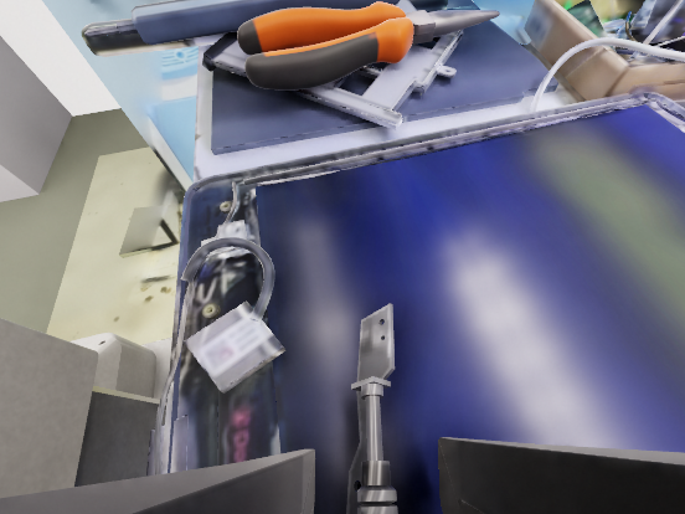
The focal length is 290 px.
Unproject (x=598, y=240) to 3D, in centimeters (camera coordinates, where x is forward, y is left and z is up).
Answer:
(10.6, -9.8, 0.6)

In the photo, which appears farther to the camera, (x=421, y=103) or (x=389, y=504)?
(x=421, y=103)

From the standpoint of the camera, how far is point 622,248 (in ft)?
0.337

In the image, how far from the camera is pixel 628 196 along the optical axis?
11.6 cm

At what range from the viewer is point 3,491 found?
0.186 metres

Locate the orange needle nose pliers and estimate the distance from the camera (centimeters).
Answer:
(271, 56), 16.0 centimeters

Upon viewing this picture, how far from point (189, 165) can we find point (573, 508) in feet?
3.902

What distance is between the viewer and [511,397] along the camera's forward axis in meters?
0.080

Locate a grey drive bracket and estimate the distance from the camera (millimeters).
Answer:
(381,98), 171 millimeters

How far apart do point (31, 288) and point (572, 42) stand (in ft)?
4.996

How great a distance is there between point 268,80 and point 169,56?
82.7 centimetres

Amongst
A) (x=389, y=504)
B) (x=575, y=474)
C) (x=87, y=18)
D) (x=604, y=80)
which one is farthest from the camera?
(x=87, y=18)

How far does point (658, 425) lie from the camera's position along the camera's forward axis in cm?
7.3

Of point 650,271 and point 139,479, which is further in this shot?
point 650,271

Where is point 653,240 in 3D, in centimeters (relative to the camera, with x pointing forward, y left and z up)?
(10.4, -11.8, 0.6)

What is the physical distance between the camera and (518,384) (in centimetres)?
8.2

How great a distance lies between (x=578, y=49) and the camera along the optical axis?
16.2 cm

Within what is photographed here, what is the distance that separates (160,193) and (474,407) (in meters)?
1.483

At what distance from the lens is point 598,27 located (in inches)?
7.34

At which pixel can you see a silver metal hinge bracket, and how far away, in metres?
(367, 468), 0.063 metres
